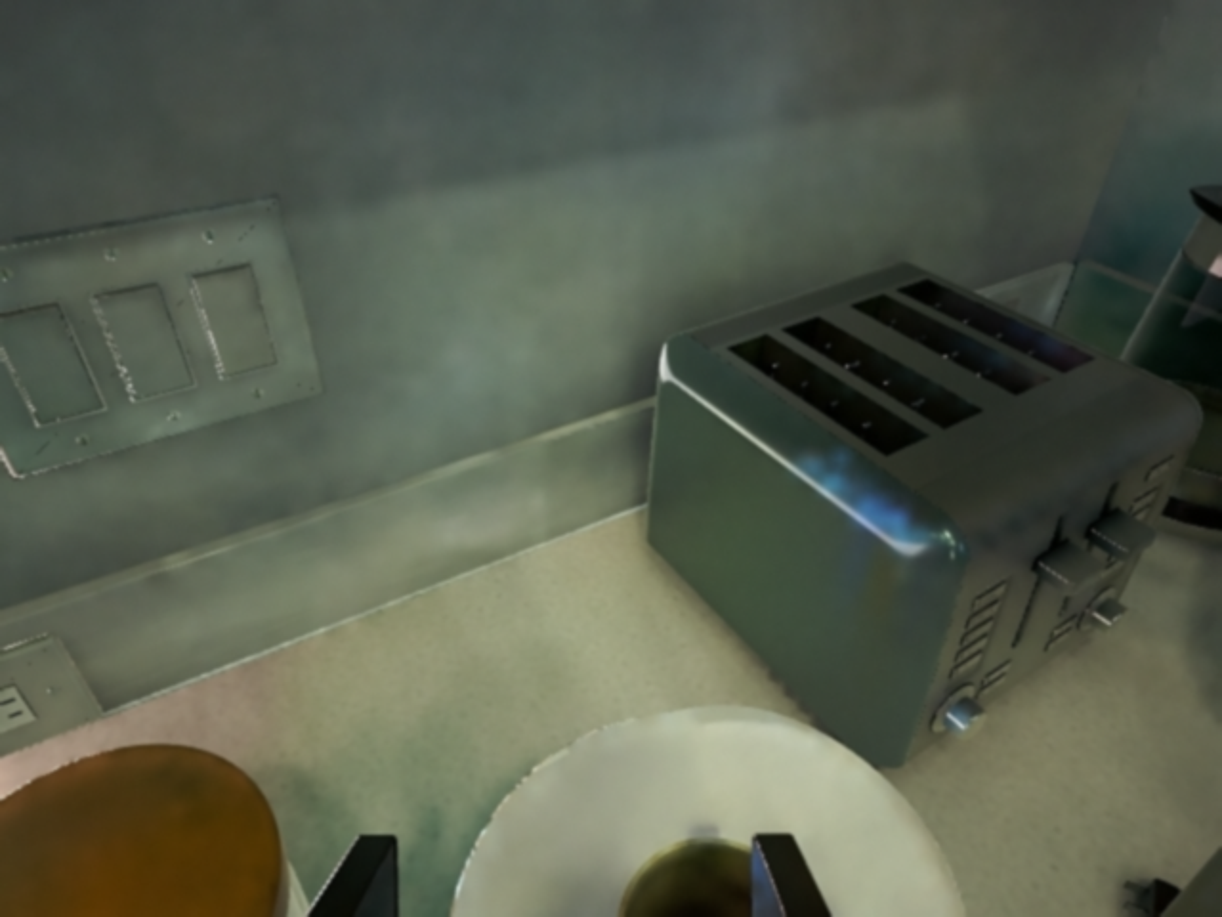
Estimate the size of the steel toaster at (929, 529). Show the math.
True size ≈ 34.4 cm
Edges: (655, 403), (1126, 620)
Size in pixels = √((1126 − 655)² + (620 − 403)²) = 519 px
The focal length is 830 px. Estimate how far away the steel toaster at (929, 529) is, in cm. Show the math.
Depth = focal length × true size / size in pixels = 830 × 34.4 / 519 = 55.0 cm
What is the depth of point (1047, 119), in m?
0.739
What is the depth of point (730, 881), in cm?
20.5
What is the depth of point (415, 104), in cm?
45.2
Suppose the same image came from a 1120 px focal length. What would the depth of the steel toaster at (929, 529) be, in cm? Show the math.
Depth = focal length × true size / size in pixels = 1120 × 34.4 / 519 = 74.2 cm
